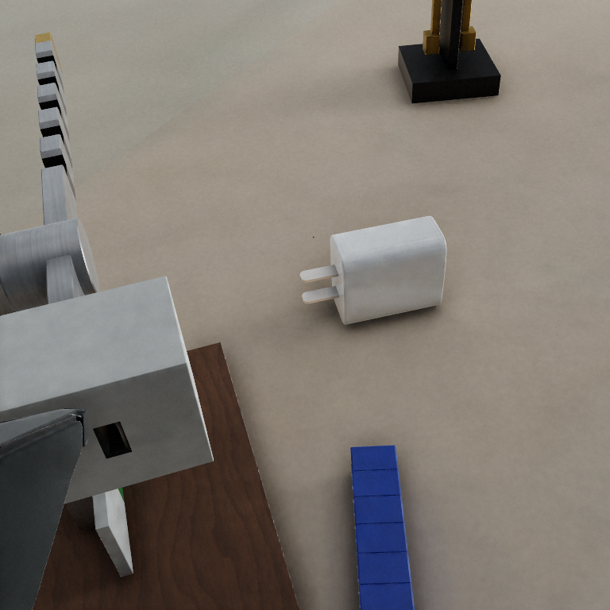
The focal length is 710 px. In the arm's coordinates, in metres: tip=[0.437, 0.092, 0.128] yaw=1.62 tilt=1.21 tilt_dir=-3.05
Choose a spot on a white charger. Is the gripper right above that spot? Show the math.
White charger: at (417, 252)
Going straight down, the gripper lands: below the image
Gap right in the image ≈ 0.025 m
Gap up in the image ≈ 0.165 m
Image right, in the arm's axes = (cos(yaw), sin(yaw)) = (cos(1.62), sin(1.62)) = (-0.049, 0.999)
Image up, in the arm's axes = (-sin(yaw), cos(yaw)) = (-0.999, -0.049)
Move = gap right × image right + gap up × image up = 0.025 × (-0.049, 0.999) + 0.165 × (-0.999, -0.049) = (-0.166, 0.017) m
Target = tip + move = (0.437, 0.092) + (-0.166, 0.017) = (0.271, 0.109) m
Length of the move = √((-0.166)² + 0.017²) = 0.167 m
Lined up (within 0.02 m)? 0.167 ≥ 0.02, so no
